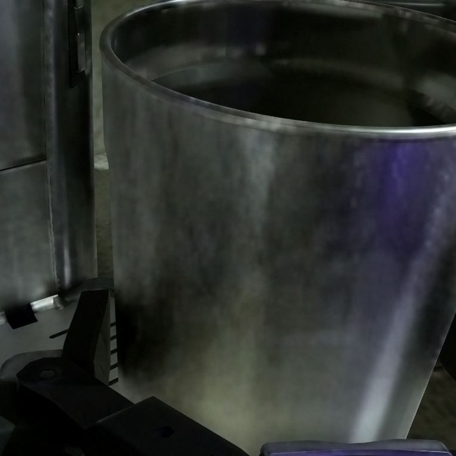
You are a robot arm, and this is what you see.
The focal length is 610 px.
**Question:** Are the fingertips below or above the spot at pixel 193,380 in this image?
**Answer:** above

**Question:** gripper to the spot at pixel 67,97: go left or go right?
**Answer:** left

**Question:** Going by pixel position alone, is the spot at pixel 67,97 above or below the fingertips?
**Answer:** above

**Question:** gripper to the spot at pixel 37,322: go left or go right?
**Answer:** left

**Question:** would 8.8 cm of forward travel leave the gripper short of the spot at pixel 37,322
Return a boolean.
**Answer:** true

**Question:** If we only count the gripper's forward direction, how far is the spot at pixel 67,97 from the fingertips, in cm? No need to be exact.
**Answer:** around 11 cm

